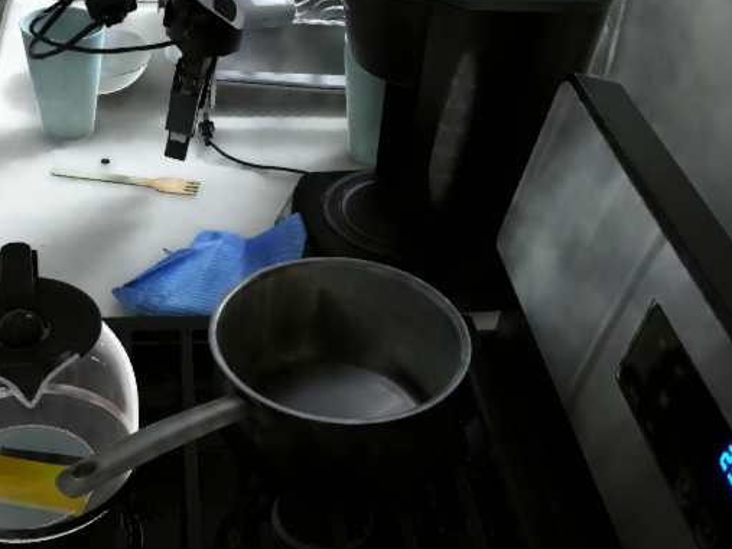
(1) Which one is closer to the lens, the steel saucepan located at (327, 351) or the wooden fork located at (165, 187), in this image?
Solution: the steel saucepan
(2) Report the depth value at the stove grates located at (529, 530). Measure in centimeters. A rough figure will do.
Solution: 85 centimetres
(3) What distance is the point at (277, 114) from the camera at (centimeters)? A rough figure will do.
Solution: 140 centimetres
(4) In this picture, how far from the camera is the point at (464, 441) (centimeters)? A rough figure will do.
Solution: 97 centimetres
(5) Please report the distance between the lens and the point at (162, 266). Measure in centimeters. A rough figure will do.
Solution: 112 centimetres
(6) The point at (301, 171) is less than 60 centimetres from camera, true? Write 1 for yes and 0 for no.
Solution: 0
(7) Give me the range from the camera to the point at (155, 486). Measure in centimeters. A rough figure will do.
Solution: 93 centimetres
